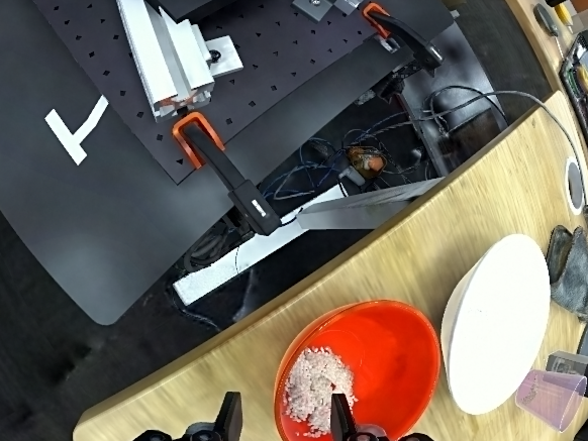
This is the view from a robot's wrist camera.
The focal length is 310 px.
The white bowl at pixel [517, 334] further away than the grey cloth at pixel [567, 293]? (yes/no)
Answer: no
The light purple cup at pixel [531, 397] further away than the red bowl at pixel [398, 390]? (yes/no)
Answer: yes
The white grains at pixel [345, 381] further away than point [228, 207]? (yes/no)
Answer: no
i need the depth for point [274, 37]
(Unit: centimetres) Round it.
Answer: Depth: 25 cm.
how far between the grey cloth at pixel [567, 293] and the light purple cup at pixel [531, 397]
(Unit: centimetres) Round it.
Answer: Estimated: 15 cm.
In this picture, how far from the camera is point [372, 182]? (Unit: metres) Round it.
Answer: About 1.09 m from the camera.
